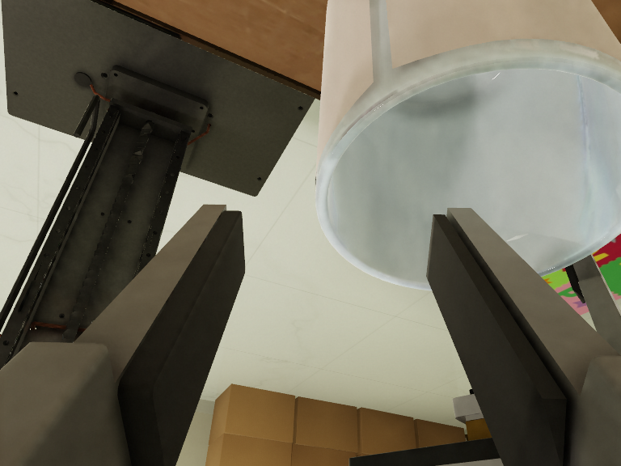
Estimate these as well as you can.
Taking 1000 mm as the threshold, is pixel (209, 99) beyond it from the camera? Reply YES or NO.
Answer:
NO
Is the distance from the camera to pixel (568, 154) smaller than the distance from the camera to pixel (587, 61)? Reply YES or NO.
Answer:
NO
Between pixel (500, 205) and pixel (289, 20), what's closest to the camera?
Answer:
pixel (500, 205)
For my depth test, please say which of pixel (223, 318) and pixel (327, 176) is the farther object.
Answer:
pixel (327, 176)
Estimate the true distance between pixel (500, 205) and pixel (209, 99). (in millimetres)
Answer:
751
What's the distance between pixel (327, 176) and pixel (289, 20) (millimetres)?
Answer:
306
